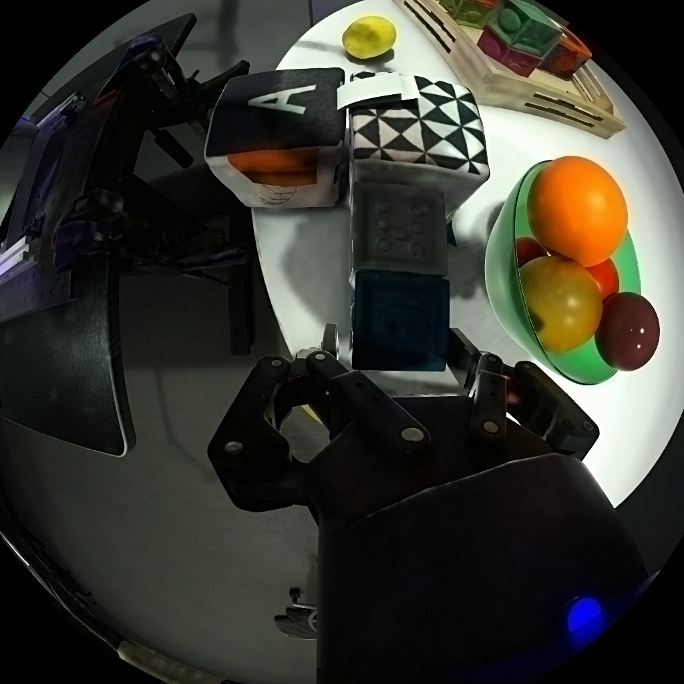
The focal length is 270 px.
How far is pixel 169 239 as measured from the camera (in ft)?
0.708

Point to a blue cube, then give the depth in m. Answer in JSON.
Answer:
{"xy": [402, 326], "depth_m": 0.148}

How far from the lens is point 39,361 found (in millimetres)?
163

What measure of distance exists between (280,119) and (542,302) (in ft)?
0.549

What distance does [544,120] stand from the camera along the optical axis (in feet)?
0.600

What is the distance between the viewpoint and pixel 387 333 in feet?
0.486

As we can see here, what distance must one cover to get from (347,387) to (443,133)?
14.1 centimetres

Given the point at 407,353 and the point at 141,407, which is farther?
the point at 141,407

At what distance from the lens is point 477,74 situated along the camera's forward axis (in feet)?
0.483

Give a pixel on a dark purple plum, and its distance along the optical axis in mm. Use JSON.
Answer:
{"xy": [623, 351], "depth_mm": 100}

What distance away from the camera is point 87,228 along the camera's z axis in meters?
0.115

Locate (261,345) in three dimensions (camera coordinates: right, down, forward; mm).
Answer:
(-286, 11, 931)

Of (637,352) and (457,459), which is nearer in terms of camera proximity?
(457,459)

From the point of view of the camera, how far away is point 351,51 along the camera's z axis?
158 mm

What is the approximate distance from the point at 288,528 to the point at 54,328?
120.1cm

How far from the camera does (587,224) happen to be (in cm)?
8.8

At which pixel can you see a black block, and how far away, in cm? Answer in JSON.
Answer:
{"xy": [302, 147], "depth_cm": 11.1}

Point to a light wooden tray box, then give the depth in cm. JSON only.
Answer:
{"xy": [499, 80], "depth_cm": 13.7}

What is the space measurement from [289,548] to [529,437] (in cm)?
138.0

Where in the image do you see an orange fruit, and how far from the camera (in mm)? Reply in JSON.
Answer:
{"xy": [575, 194], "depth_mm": 86}

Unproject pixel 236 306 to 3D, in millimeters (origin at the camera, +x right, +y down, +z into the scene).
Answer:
(-338, -113, 820)

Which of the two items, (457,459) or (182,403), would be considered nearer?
(457,459)
